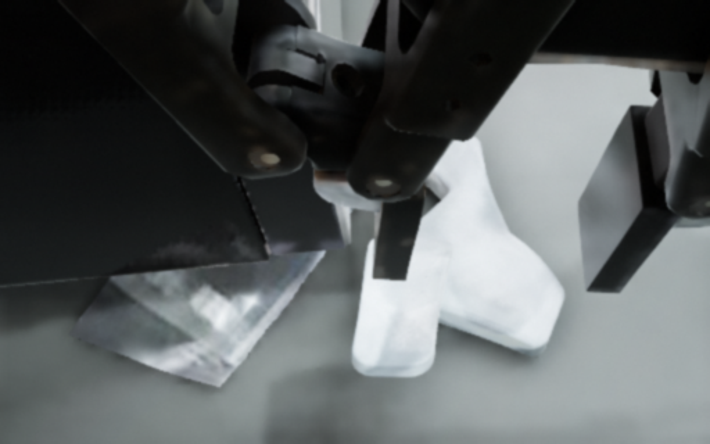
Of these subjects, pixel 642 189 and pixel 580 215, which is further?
pixel 580 215

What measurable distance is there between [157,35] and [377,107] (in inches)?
1.23

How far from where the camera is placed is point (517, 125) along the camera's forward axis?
11.52 inches

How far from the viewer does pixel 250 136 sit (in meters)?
0.115

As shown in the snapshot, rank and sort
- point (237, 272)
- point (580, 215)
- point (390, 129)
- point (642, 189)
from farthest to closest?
point (237, 272), point (580, 215), point (642, 189), point (390, 129)

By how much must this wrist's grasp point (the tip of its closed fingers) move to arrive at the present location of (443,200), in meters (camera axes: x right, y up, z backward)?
(-0.001, 0.010, -0.086)

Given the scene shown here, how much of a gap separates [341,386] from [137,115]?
106mm

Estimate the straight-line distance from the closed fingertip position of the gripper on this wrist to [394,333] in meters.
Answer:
0.058

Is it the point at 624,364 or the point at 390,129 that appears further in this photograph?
the point at 624,364

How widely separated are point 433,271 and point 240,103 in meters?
0.137

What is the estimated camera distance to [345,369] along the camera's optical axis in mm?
250

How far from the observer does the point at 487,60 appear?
91 mm

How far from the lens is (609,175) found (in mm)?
154

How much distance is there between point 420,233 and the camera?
0.255 metres

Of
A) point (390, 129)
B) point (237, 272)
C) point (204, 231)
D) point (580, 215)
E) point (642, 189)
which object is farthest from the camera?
point (237, 272)

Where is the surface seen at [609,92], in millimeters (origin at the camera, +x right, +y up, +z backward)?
(92, 47, -296)

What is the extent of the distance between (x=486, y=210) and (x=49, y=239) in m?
0.130

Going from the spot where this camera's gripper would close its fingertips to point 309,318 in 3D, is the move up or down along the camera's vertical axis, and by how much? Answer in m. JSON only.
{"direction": "down", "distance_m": 0.028}

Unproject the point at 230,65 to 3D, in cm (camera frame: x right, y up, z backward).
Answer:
(-1.6, 2.0, -10.6)

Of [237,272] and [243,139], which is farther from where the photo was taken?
[237,272]

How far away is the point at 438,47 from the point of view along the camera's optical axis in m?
0.089

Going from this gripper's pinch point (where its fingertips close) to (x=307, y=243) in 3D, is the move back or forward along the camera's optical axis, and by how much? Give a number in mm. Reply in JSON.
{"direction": "forward", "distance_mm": 65}

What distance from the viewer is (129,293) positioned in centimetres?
26.6

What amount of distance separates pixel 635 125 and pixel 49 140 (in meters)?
0.132

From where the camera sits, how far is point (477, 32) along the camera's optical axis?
0.282ft

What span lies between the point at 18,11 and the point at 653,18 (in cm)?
12.2

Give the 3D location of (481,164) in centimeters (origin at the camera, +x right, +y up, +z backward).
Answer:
(4.1, 1.9, -26.5)
